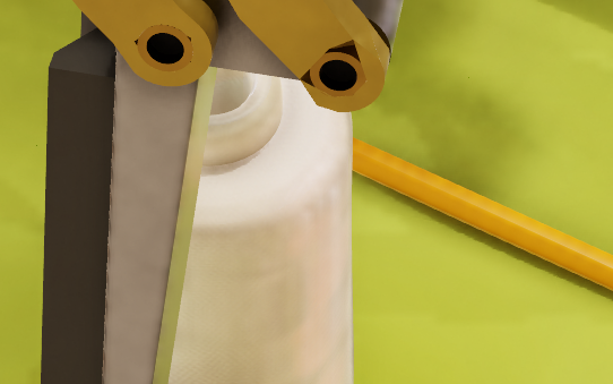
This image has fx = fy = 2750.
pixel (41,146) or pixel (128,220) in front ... pixel (128,220)
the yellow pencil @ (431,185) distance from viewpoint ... 0.592 m
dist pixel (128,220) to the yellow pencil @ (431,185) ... 0.286 m
